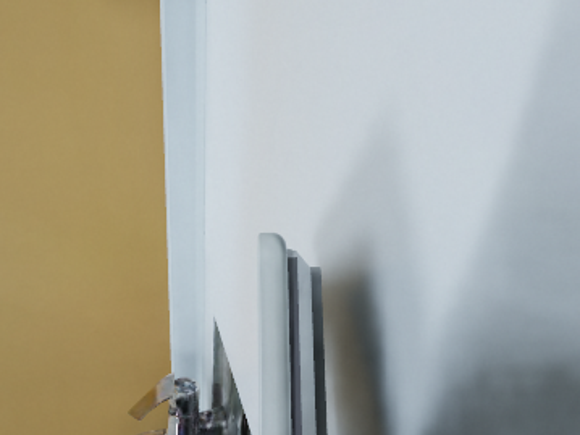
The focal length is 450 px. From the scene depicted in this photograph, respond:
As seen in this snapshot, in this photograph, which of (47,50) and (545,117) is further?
(47,50)

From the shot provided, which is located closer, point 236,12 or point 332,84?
point 332,84

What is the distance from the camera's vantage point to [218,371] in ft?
2.080

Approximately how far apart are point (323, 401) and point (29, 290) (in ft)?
1.960

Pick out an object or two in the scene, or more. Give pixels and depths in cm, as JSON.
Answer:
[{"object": "sink faucet", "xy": [210, 432], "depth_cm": 62.2}]

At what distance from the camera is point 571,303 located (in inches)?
4.17

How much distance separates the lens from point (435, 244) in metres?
0.151

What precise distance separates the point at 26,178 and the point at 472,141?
0.574 metres

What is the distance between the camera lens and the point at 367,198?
0.631 ft

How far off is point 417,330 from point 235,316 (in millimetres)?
321

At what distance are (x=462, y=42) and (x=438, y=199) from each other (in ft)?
0.150

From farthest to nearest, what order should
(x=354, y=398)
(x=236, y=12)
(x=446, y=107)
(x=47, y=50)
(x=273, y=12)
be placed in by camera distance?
(x=47, y=50), (x=236, y=12), (x=273, y=12), (x=354, y=398), (x=446, y=107)

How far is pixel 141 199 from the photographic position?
617mm

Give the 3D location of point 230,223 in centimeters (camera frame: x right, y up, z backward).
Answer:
(-6.3, -0.8, -46.1)

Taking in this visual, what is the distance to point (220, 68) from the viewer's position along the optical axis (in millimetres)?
471

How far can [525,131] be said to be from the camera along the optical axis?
118 mm

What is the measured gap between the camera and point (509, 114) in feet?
0.401

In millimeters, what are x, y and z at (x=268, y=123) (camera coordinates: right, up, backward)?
(-16, 63, -320)
